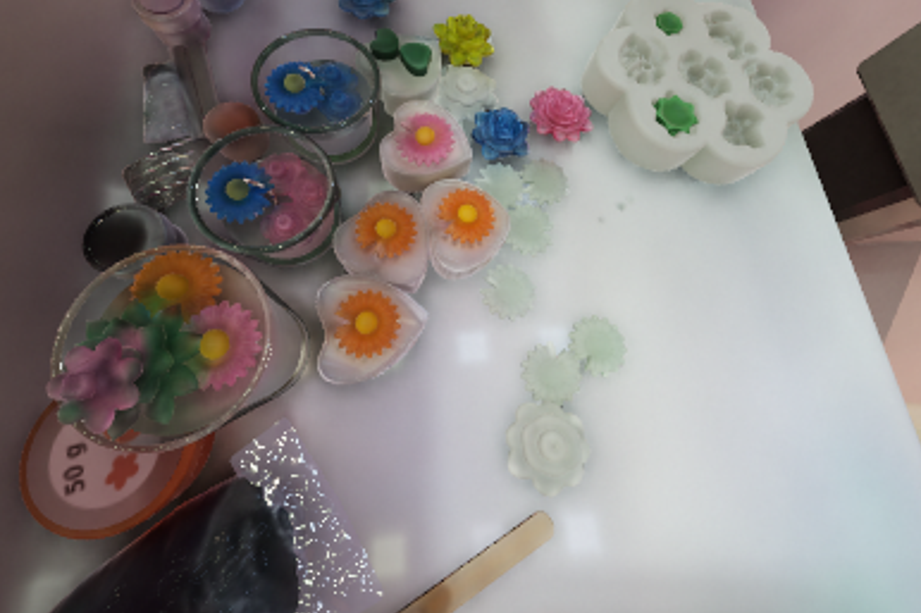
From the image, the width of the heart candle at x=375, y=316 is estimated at 4.2 cm.
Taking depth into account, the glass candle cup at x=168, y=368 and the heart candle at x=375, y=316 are 7.0 cm apart.
